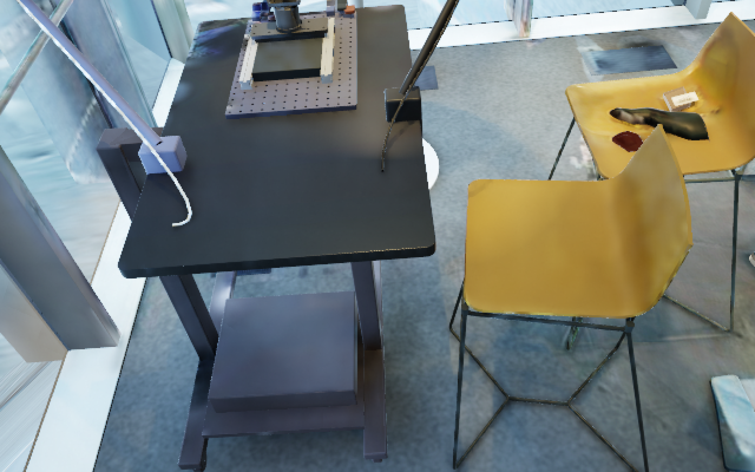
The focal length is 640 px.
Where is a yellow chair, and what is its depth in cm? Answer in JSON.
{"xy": [639, 218], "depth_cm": 151.5}
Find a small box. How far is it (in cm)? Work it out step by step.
Location: (674, 102)
Opposite edges: (666, 103), (695, 93)
Size in the image = √((695 - 666)² + (103 - 93)²) = 31 px
Actual size ≈ 9.4 cm
Distance from the camera = focal length · actual size / size in the image = 640 · 9.4 / 31 = 194.1 cm
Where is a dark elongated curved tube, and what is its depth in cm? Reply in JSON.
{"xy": [677, 125], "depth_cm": 180.3}
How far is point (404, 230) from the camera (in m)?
1.184
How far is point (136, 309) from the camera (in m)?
2.432
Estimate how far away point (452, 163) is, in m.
2.891
